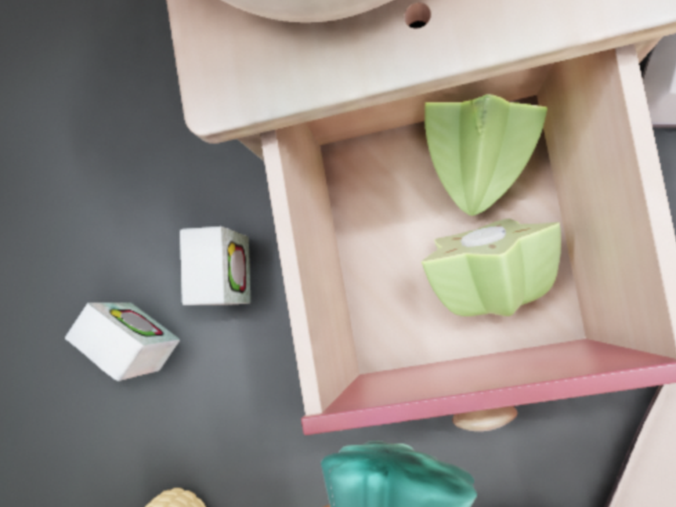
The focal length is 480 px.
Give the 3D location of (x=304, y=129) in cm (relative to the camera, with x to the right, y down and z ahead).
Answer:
(-1.4, -5.2, 21.0)

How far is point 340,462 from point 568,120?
0.17 m

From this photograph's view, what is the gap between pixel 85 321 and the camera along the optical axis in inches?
9.21

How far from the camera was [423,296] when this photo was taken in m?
0.23

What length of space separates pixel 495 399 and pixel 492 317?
87mm

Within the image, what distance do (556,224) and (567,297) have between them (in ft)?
0.15

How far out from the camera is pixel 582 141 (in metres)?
0.18

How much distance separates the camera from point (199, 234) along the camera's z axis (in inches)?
8.96

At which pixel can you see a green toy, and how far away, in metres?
(509,274), 0.173 metres

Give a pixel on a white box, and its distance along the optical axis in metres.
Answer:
[130,336], 0.230 metres

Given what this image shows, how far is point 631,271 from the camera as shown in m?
0.15

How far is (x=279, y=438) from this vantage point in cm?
24.6

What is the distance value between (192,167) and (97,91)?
76 mm

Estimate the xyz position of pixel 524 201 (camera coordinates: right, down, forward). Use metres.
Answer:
(0.086, -0.023, 0.221)

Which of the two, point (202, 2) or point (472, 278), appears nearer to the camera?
point (202, 2)

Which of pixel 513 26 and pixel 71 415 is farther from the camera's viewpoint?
pixel 71 415

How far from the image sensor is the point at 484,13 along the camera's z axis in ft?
0.45

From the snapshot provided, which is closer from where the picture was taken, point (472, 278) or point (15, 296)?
point (472, 278)

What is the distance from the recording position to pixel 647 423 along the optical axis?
0.672ft
